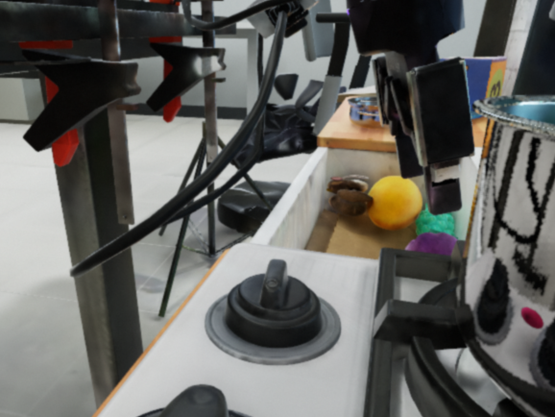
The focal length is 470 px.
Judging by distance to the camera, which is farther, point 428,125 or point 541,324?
point 428,125

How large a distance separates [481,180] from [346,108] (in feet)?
2.265

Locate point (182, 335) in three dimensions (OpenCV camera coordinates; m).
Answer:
(-0.034, 0.046, 0.166)

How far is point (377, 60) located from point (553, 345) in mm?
350

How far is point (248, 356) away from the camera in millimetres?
154

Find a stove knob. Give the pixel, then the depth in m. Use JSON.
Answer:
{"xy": [274, 313], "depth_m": 0.160}

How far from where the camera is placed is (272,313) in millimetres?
160

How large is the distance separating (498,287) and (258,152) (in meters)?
0.253

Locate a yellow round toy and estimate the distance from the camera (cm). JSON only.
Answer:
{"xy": [390, 192], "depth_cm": 51.7}

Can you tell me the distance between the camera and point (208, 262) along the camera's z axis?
1.509 meters

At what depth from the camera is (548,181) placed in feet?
0.308

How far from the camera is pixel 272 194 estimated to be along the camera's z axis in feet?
6.236

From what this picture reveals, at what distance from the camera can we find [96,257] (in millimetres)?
174

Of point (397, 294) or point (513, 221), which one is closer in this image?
point (513, 221)

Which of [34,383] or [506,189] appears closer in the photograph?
[506,189]

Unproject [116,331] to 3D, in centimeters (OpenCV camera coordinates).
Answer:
(-24.4, 18.6, 69.8)

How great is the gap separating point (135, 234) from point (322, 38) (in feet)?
5.378

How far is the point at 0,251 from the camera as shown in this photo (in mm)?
1536

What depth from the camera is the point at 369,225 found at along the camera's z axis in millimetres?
559

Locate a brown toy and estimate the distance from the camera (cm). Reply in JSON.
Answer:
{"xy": [342, 187], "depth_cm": 54.3}
